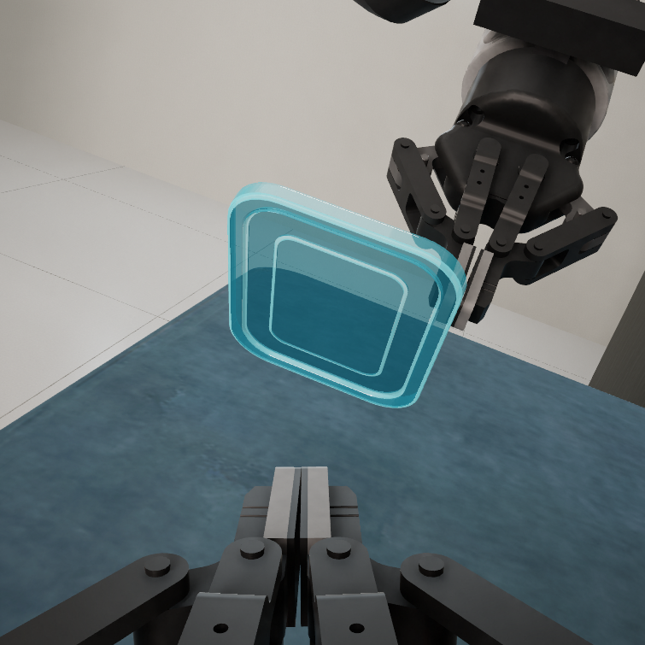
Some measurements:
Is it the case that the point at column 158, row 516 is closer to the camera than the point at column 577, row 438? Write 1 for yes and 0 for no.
1
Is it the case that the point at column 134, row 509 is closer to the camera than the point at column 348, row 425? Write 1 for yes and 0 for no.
1
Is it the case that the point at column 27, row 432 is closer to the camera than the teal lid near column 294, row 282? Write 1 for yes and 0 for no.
0
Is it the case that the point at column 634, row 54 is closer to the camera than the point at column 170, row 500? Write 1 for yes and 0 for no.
1
